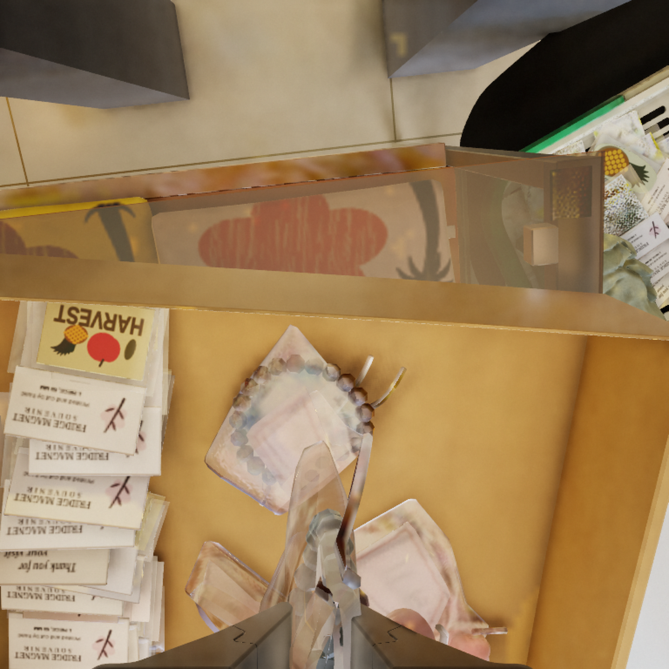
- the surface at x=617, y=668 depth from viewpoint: 11.4 inches
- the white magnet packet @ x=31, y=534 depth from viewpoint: 12.0 inches
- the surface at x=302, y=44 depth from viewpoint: 40.8 inches
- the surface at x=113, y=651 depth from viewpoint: 13.7 inches
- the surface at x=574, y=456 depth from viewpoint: 13.1 inches
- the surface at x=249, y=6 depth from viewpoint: 40.1 inches
